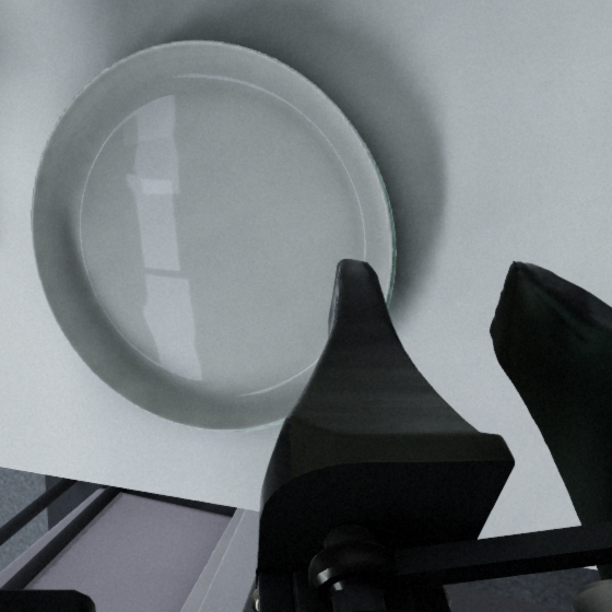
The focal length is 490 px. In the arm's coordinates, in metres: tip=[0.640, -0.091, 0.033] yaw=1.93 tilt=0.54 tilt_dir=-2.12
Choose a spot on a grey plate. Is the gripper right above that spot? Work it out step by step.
Grey plate: at (223, 167)
Where the gripper would land: (434, 248)
Offset right in the picture: about -0.099 m
Offset up in the picture: about 0.036 m
Picture right, in the arm's axes = (cos(yaw), sin(yaw)) = (cos(1.93), sin(1.93)) = (-0.352, 0.936)
Picture up, in the arm's axes = (-sin(yaw), cos(yaw)) = (-0.936, -0.352)
Move = offset right * picture right + offset up * picture up = -0.099 * (-0.352, 0.936) + 0.036 * (-0.936, -0.352) = (0.001, -0.105) m
New position = tip + move = (0.640, -0.091) + (0.001, -0.105) = (0.641, -0.196) m
Distance to move = sqrt(0.001^2 + (-0.105)^2) = 0.105 m
Lined up (within 0.02 m)? 0.105 >= 0.02, so no
